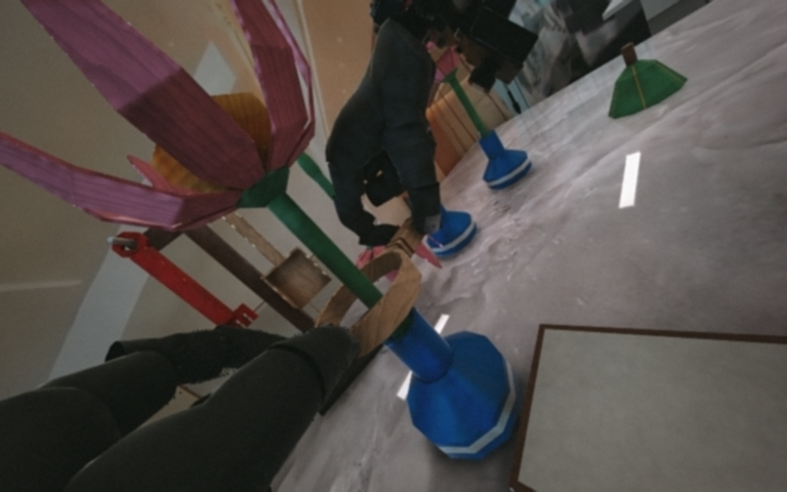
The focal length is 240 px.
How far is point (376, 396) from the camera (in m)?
0.266
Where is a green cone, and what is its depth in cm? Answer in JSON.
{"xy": [629, 90], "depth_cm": 35.4}
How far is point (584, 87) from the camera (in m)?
0.591
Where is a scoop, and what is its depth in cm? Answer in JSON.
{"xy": [296, 273], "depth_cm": 31.5}
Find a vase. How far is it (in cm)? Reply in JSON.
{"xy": [443, 393], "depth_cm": 16.2}
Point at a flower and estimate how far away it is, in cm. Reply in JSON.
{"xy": [171, 107], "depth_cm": 7.3}
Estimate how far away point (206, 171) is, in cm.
8.8
